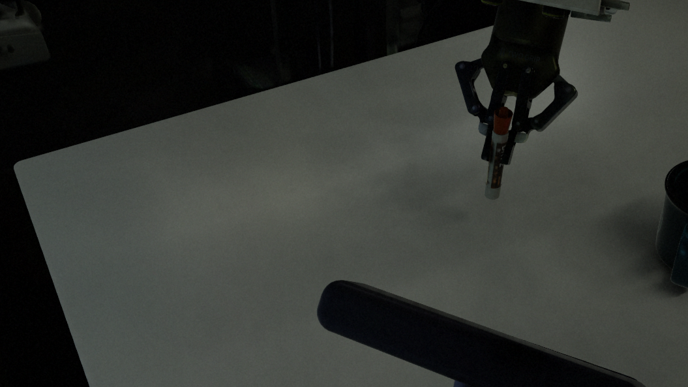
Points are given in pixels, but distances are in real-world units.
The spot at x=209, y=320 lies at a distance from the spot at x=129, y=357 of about 0.09 m.
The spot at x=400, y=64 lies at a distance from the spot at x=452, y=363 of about 0.95 m.
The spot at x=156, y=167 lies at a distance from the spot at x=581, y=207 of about 0.53 m.
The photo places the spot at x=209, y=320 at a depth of 1.00 m.
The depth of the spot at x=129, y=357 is 0.96 m.
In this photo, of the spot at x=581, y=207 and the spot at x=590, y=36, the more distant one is the spot at x=590, y=36.
